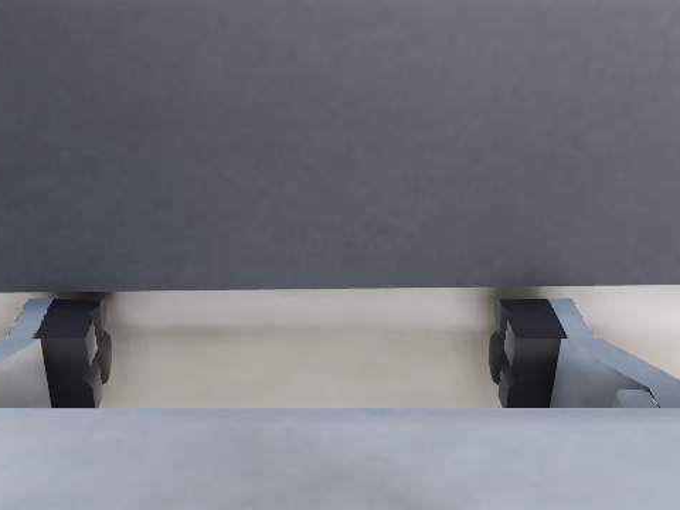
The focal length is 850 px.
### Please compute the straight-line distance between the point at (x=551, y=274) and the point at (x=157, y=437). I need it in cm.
Roughly 9 cm in a straight line.

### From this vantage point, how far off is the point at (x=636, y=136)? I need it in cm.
Depth: 16 cm.

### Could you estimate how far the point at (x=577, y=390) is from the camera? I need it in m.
It's 0.16 m away.

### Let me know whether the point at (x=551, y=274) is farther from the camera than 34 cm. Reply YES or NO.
NO.

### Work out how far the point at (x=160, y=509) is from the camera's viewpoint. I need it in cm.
The depth is 10 cm.

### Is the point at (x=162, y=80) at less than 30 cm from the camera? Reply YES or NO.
YES.

